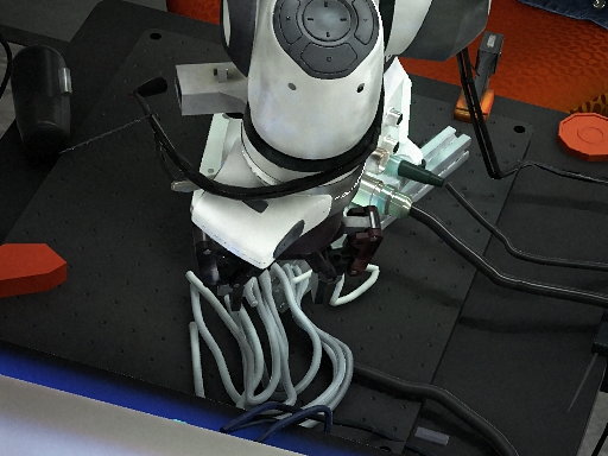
What's the as-the-crow-flies distance from the black cable @ <420, 213> to the black rounded cylinder @ <39, 124>? Reply in plain English.
Answer: Between the black cable @ <420, 213> and the black rounded cylinder @ <39, 124>, the distance is 0.35 metres.
Find the distance between the coiled grey cable @ <253, 347> and the camera. Reply in plain English.
Answer: Judging by eye, the coiled grey cable @ <253, 347> is 1.75 metres from the camera.
closer to camera: the spot at <278, 173> or the orange disc @ <587, 141>? Reply in plain English.
Answer: Comparing the spot at <278, 173> with the orange disc @ <587, 141>, the nearer to the camera is the spot at <278, 173>.
